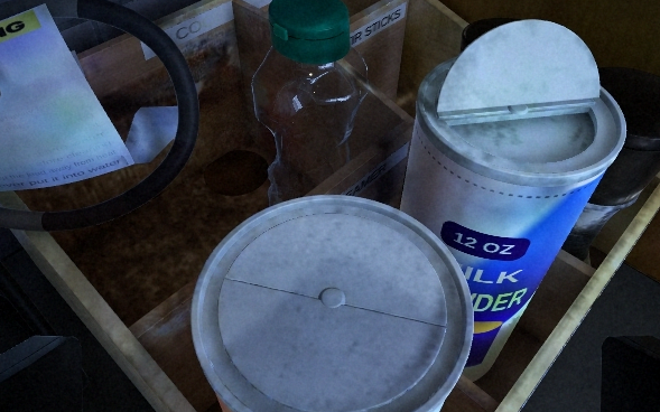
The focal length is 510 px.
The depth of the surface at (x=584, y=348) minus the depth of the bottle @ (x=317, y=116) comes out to 74 millimeters.
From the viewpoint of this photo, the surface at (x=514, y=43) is 187 millimeters away.
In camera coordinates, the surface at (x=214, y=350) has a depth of 133 millimeters.
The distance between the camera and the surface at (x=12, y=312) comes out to 338 millimeters.
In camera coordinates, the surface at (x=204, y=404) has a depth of 291 millimeters.
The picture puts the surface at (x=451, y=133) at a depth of 190 millimeters.
